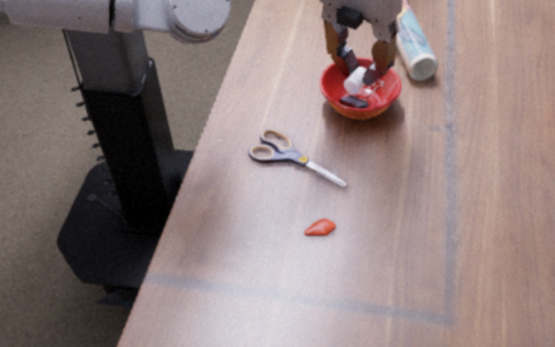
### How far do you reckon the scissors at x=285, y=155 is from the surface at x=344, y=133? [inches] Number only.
5.2

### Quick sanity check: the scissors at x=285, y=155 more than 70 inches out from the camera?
No

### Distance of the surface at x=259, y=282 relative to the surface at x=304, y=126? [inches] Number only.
14.3

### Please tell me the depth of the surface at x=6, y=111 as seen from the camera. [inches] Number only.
101.4

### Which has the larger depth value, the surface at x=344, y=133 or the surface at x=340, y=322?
surface at x=344, y=133

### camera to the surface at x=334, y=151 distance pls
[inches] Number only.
46.3

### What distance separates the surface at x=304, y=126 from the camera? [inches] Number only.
48.2

